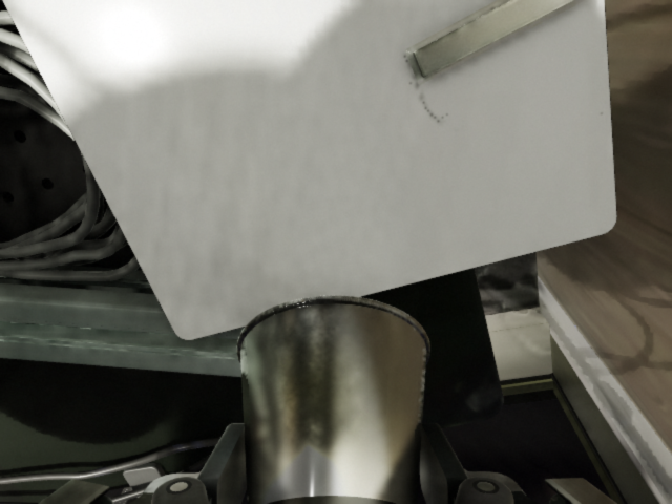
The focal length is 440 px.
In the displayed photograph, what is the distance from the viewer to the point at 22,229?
0.795ft

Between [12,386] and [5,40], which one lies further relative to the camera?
[12,386]

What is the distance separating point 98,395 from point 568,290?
2.734 feet

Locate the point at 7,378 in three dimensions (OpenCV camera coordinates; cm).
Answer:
(-22.4, 8.6, 30.1)

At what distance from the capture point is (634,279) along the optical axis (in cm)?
59.4

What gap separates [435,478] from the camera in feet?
0.405

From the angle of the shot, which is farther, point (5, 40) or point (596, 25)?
point (5, 40)

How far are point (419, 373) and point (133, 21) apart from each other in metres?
0.158

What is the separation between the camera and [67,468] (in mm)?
334

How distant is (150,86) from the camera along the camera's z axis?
0.541ft

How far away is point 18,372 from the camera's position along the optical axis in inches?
11.74

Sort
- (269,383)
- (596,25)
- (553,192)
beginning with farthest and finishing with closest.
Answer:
(553,192) > (596,25) > (269,383)

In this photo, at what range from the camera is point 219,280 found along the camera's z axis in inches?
7.72

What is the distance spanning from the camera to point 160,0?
0.154 m

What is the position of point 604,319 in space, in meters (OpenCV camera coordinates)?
(0.438, 0.110, 0.720)

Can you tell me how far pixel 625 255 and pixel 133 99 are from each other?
650 mm

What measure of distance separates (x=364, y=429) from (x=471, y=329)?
157 mm
